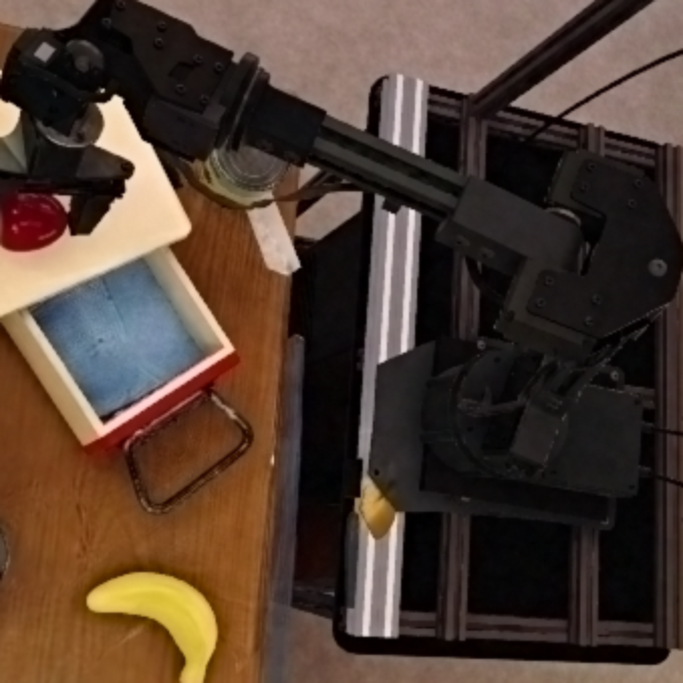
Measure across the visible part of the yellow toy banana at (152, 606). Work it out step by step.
True size ≈ 8.8 cm
Edge pixels: (117, 578), (211, 654)
Size in the image = √((211 − 117)² + (654 − 578)²) = 121 px
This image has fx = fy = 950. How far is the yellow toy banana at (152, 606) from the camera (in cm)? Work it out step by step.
Distance from the camera = focal length × true size ÷ size in the image = 950 × 8.8 ÷ 121 = 69.1 cm
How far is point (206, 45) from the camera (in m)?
0.46
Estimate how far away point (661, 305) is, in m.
0.45
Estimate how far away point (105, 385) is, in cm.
68.4
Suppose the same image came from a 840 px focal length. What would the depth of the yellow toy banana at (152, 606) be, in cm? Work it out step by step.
Distance from the camera = focal length × true size ÷ size in the image = 840 × 8.8 ÷ 121 = 61.1 cm
